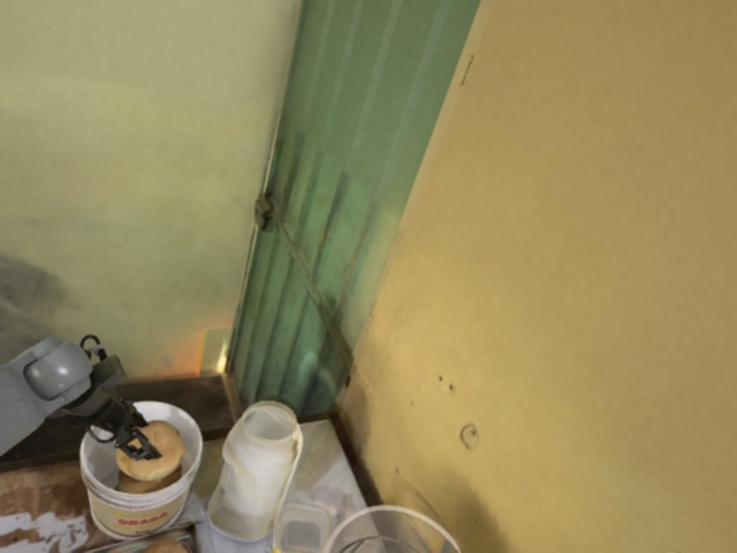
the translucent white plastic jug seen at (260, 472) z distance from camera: 97.8 centimetres
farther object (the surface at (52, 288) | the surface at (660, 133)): The surface at (52, 288)
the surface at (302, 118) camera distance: 172.8 centimetres
